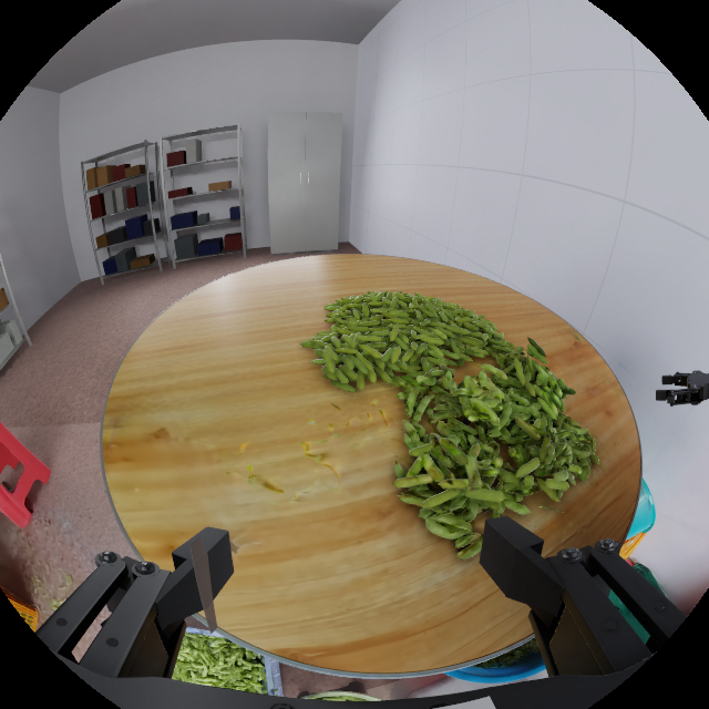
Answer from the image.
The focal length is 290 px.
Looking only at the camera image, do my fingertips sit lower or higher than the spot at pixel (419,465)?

lower

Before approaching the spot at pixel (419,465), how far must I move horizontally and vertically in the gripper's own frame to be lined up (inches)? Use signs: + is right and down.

[2.9, 1.5]

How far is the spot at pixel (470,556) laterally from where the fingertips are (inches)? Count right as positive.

4.7

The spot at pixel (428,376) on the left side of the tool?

no

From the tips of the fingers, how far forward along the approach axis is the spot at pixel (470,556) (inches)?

7.5

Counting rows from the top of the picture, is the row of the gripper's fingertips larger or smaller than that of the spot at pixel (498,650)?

smaller

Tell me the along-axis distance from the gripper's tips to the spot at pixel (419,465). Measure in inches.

10.3

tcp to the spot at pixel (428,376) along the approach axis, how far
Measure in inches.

14.3

